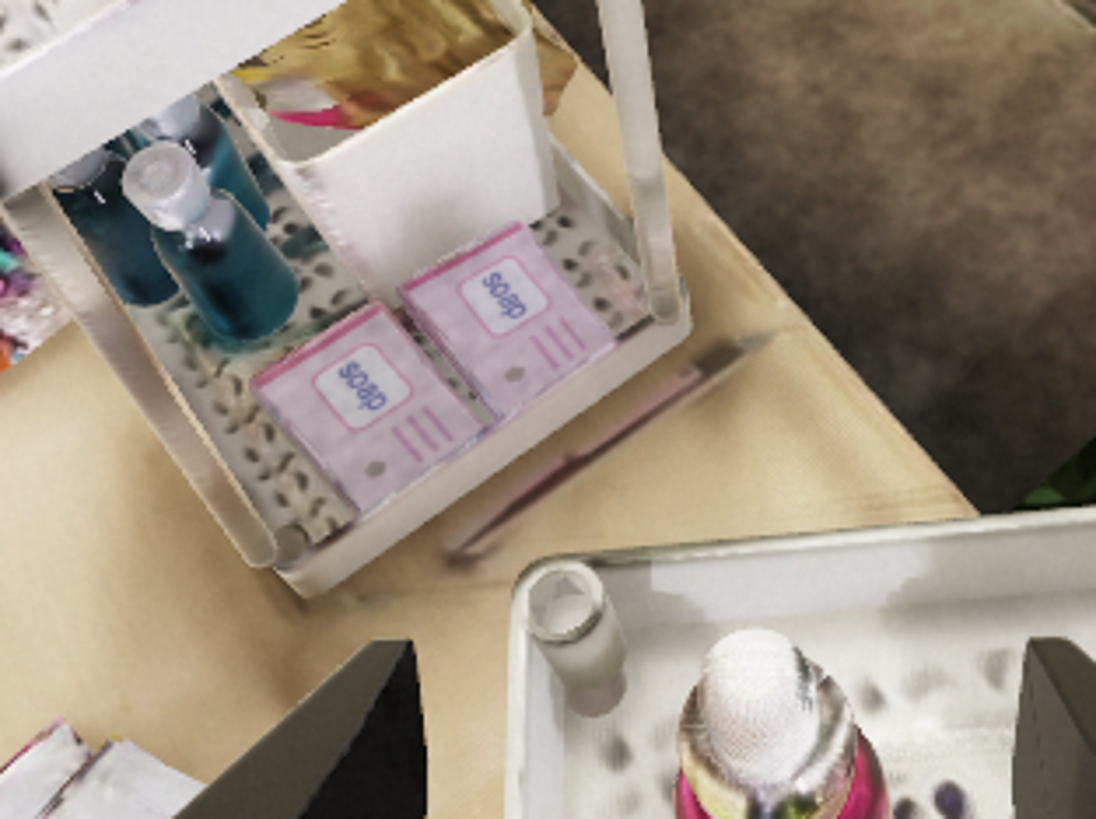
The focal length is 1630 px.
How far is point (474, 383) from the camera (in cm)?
56.9
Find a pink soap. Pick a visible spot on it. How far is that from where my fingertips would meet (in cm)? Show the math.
Where the fingertips would meet: pixel (720, 705), depth ≈ 11.5 cm
Pink soap: pixel (516, 323), depth ≈ 57.9 cm
Ahead = object depth − fingertip depth = 57.9 − 11.5 = 46.4 cm
Right of the fingertips ≈ -7.3 cm
Down from the fingertips ≈ -0.8 cm
Distance = √(ahead² + right² + down²) = √(46.4² + (-7.3)² + (-0.8)²) = 47.0 cm
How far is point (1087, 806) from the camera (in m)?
0.093
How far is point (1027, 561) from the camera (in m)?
0.272
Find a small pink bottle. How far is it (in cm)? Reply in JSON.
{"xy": [765, 754], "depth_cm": 18.7}
